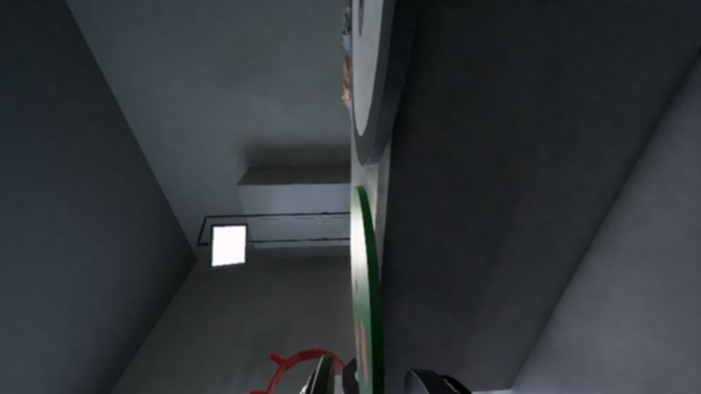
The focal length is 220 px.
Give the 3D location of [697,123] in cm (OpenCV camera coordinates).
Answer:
(10.5, -2.2, 6.8)

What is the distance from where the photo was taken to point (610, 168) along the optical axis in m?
0.082

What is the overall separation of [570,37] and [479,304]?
0.352ft

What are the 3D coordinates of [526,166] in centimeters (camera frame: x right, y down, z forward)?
(6.2, -1.1, 8.0)

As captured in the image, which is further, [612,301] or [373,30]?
[612,301]

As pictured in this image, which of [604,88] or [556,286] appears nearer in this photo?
[604,88]

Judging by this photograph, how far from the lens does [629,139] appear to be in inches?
3.06

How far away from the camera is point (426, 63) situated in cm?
6.4

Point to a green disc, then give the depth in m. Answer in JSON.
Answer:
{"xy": [374, 340], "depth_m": 0.073}

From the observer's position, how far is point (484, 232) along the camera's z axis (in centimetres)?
9.1

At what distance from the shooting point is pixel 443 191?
82mm

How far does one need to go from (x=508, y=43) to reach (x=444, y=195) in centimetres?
4.8

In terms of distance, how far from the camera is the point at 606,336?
93mm

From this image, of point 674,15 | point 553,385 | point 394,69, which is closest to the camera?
point 394,69

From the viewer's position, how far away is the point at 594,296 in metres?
0.097

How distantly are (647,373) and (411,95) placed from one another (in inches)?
5.10

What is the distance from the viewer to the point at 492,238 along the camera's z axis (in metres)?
0.092
